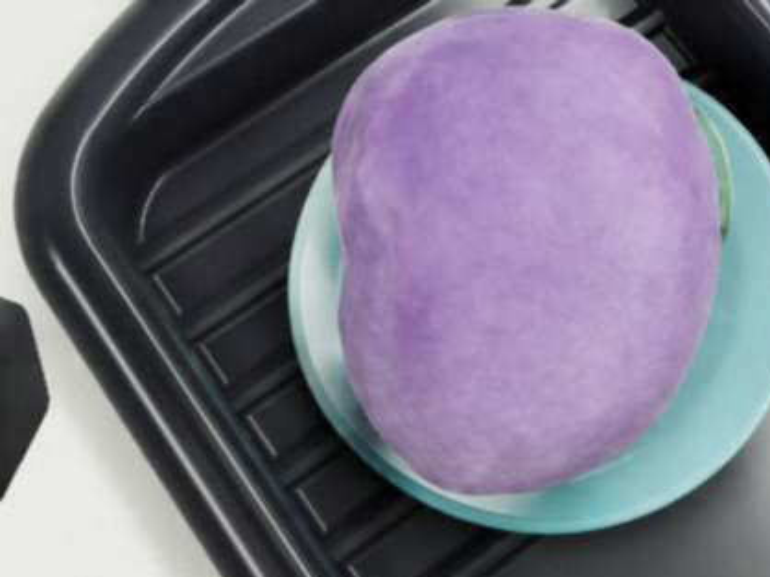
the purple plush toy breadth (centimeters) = 6.2
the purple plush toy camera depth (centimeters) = 16.3
